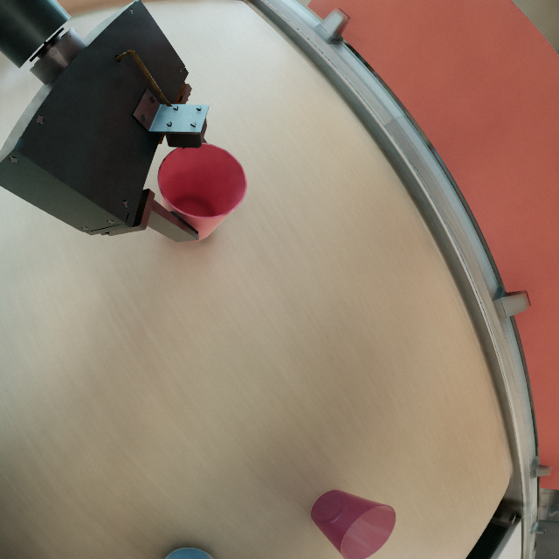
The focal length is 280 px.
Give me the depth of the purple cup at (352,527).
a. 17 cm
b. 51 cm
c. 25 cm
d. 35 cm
c
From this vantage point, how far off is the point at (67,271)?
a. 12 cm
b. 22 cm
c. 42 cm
b
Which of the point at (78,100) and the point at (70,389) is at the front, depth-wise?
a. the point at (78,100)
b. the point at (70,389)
a
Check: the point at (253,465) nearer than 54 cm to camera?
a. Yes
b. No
a
